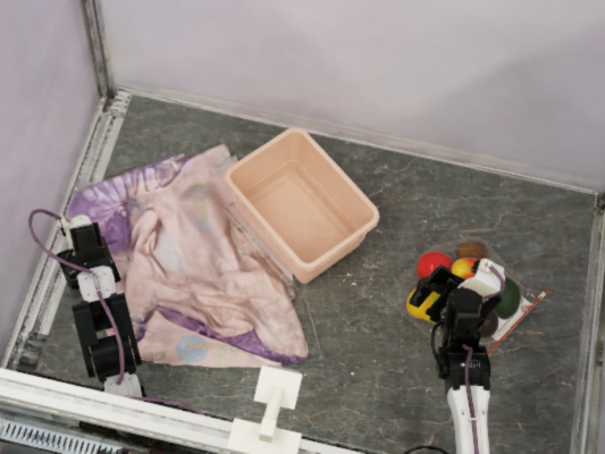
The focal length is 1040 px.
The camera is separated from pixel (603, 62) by 2.07 m.
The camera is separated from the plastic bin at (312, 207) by 2.36 m.
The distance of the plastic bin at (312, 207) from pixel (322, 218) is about 0.04 m.
